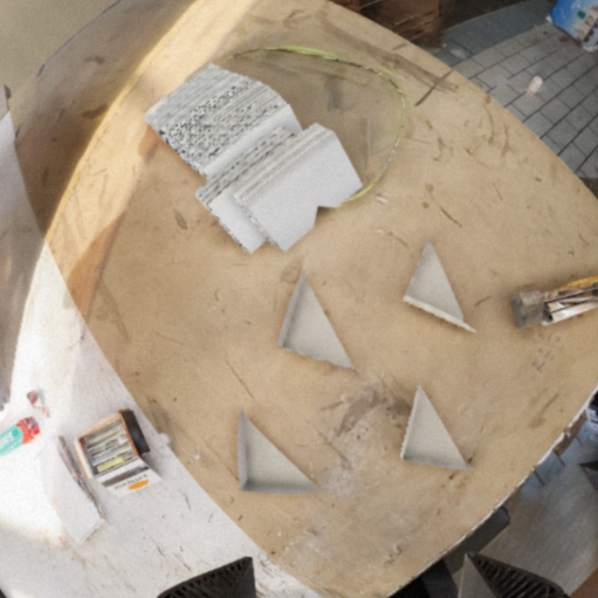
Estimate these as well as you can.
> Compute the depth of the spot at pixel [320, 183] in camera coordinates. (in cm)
28.3
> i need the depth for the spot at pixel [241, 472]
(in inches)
10.1
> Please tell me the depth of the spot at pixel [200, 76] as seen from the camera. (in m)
0.320
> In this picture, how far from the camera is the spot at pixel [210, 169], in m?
0.272
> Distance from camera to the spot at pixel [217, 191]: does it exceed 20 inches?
no
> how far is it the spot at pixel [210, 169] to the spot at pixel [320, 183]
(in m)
0.094
